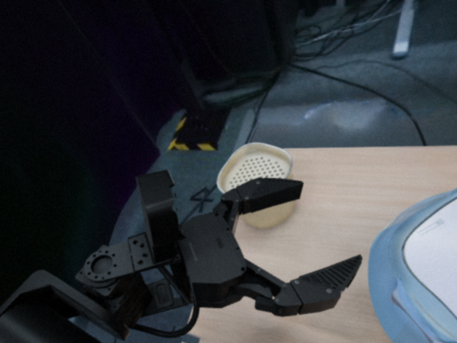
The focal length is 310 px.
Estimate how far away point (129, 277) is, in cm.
30.6
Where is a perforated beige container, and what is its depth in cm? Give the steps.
Location: (282, 160)
Endpoints: (219, 172), (290, 155)
Apparent span = √((290 − 219)² + (172 − 155)²) = 73 px
Physical span ≈ 15.2 cm
Depth = focal length × physical span ÷ apparent span = 310 × 15.2 ÷ 73 = 64.5 cm
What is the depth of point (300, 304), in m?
0.27
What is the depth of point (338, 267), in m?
0.29
